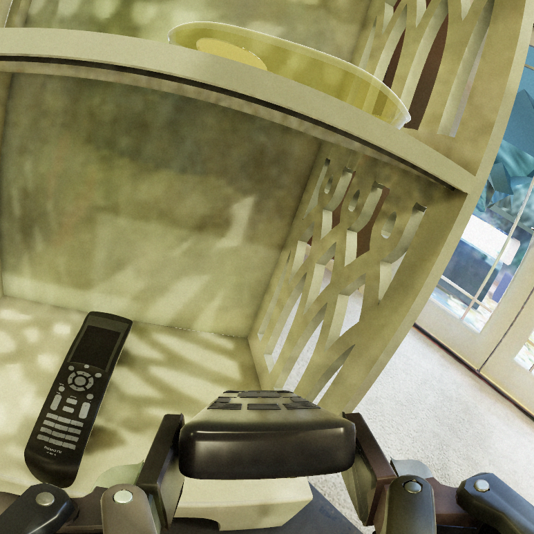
[request] whats the distance gripper tips -> the black remote control located at (100,356)
A rough figure will do.
[reply] 27 centimeters, roughly.
